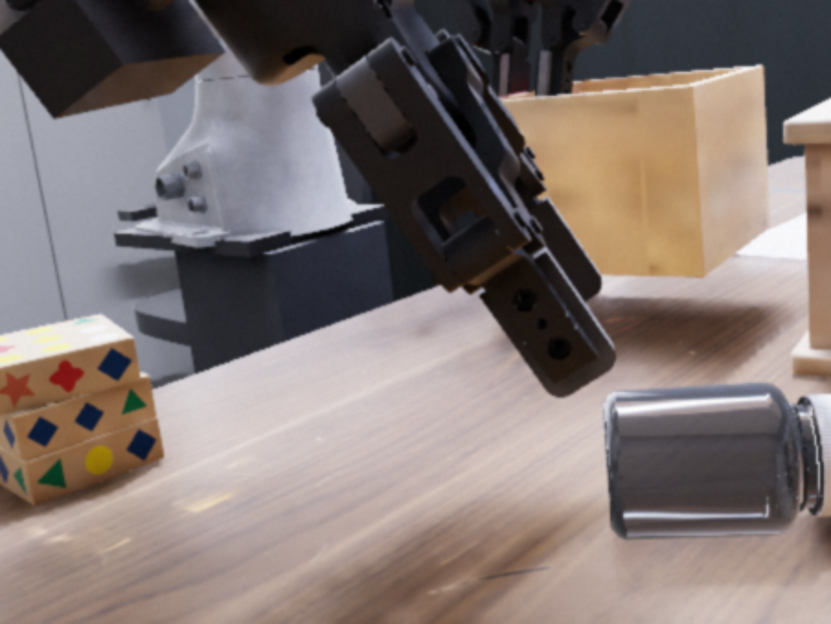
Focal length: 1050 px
Of the dark grey bottle at <692, 485> and the wooden puzzle cube, the one in front from the camera's view is the dark grey bottle.
Width-wise, the dark grey bottle at <692, 485> comes in at 6 cm.
Going straight from the wooden puzzle cube at <48, 439> to the dark grey bottle at <692, 485> covers 25 cm.
